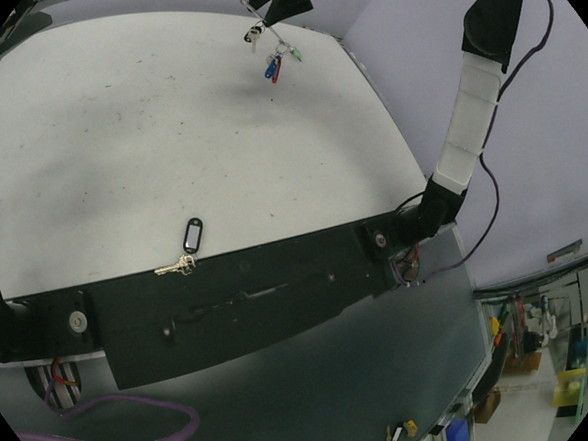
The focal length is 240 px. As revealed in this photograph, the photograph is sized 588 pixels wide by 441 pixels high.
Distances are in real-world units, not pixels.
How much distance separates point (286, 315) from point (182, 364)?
0.150 metres

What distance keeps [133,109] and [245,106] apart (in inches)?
8.06

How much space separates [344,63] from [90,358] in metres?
0.918

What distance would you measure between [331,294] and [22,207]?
0.487m

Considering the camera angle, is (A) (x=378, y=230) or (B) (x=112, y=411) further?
(A) (x=378, y=230)

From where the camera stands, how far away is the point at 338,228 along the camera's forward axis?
0.394 meters

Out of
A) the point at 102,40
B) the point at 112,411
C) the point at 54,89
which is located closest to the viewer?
the point at 112,411

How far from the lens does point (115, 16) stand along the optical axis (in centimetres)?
36.1

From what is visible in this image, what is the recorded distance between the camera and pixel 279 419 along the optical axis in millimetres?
245

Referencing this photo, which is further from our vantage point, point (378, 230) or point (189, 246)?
point (378, 230)

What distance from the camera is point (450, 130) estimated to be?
0.263m

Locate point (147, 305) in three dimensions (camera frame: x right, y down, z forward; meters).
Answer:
(-0.173, 0.100, 0.238)

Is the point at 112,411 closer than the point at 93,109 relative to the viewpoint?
Yes

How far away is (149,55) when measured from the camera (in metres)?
0.364

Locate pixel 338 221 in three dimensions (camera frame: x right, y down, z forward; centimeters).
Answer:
(7.6, 0.2, 40.3)

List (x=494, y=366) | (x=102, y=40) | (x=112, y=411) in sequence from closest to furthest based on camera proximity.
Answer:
(x=112, y=411)
(x=102, y=40)
(x=494, y=366)

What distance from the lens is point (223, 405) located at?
0.747ft

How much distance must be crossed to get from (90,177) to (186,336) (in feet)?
0.835

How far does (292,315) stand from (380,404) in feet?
0.767

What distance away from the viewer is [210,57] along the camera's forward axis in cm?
42.8

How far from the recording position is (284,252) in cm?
33.8

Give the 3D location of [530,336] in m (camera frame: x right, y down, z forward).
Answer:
(1.039, 0.510, 0.608)

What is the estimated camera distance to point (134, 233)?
0.857 ft
